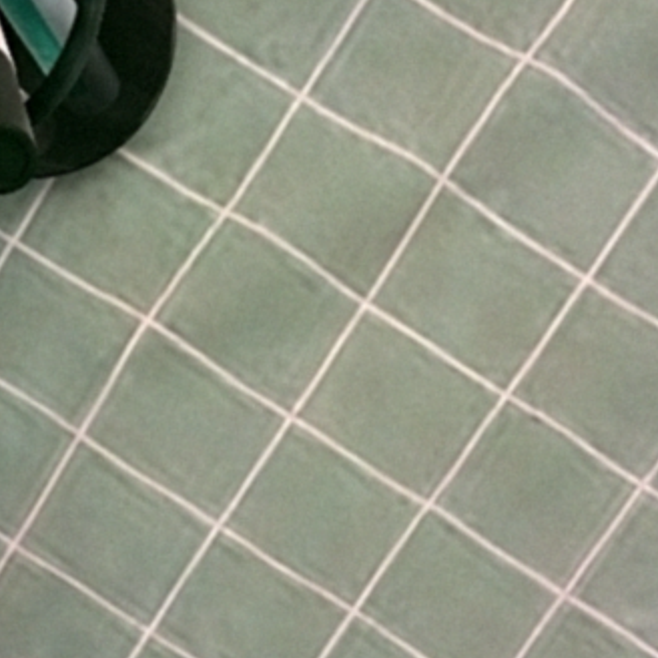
Query: Tell me the distance from the viewpoint to the spot at pixel column 21, row 125.
Result: About 22.5 centimeters
Query: distance camera the spot at pixel column 33, row 121
Result: About 25.3 centimeters
Query: Say the depth of the spot at pixel column 25, row 25.
Result: About 30.2 centimeters
Query: Guess how far the spot at pixel column 9, row 29 is from the lens.
Result: About 34.5 centimeters
Query: Between the spot at pixel column 25, row 25 and the spot at pixel column 33, row 121, what's the distance?
Result: About 6.0 centimeters
